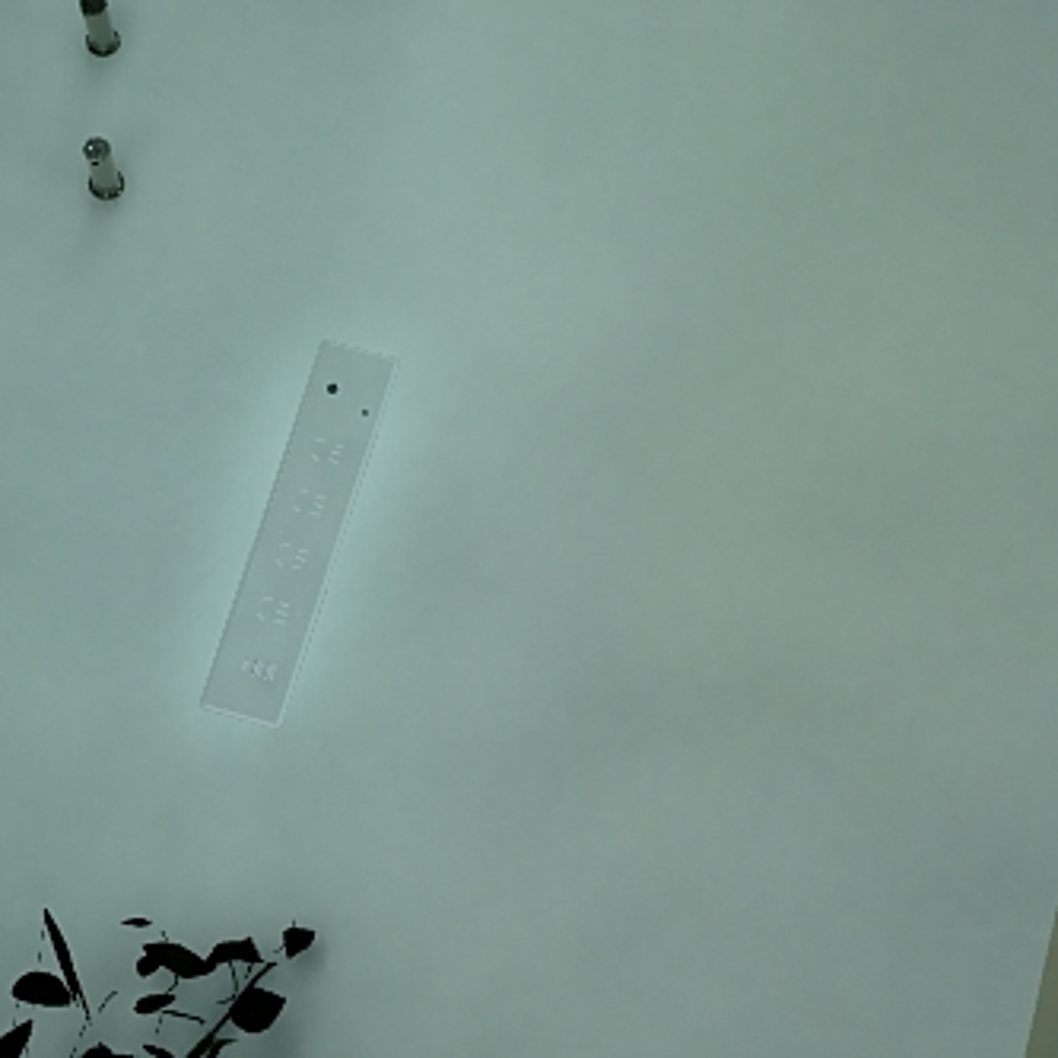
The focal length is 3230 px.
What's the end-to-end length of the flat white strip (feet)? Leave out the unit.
1.0

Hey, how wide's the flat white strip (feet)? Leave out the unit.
0.2

